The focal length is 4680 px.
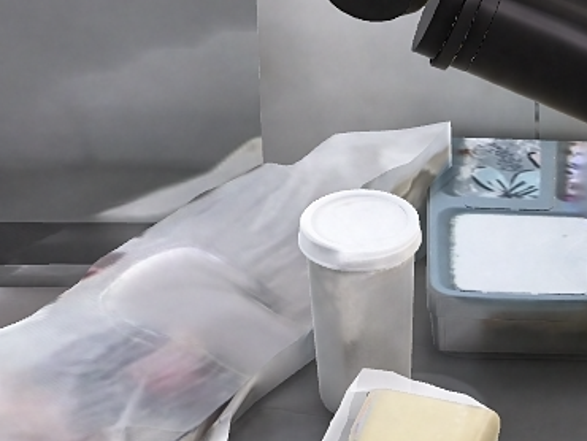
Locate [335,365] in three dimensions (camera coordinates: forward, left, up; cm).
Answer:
(316.5, -2.8, -9.8)

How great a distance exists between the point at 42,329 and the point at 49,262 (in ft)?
0.59

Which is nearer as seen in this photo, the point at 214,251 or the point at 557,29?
the point at 557,29

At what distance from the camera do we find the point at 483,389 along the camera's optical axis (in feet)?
10.55

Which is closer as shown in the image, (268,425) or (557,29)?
(557,29)

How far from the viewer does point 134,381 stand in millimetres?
3165

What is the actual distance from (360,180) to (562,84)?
0.53 m

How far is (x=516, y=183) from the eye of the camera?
3.34 m

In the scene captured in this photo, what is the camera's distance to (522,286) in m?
3.24

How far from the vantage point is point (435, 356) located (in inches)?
128.05

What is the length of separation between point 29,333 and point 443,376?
0.29m

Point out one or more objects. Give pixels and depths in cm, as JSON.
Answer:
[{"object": "lidded container", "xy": [519, 202], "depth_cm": 332.2}]

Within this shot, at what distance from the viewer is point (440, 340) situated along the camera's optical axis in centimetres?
325.2

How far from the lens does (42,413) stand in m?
3.13

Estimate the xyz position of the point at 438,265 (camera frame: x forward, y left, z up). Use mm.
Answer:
(3260, -101, -31)

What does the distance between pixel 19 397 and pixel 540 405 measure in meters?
0.36

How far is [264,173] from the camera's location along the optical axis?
329.7cm

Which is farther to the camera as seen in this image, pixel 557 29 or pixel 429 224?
pixel 429 224
